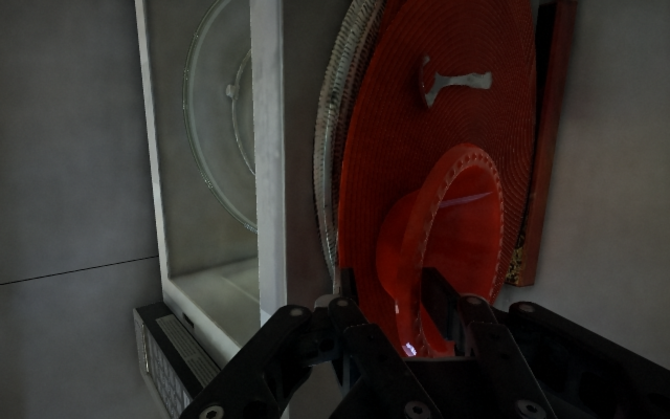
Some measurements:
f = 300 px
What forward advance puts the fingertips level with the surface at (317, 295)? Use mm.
Close to 17 mm.
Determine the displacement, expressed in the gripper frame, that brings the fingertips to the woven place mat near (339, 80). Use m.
You'd move 0.026 m left, 0.113 m up and 0.026 m forward.
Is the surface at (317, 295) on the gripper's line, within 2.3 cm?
Nope.
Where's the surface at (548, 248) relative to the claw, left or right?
right
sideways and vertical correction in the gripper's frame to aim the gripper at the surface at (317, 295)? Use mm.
The alignment correction needed for the surface at (317, 295) in gripper coordinates is 40 mm left and 17 mm down.
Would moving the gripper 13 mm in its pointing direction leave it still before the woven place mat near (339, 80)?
Yep.
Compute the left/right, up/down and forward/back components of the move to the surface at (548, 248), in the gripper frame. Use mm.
In the end effector's frame, the offset from the fingertips to the surface at (548, 248) is 320 mm right, 86 mm down and 296 mm forward.
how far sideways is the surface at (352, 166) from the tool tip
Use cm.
Roughly 1.9 cm left.
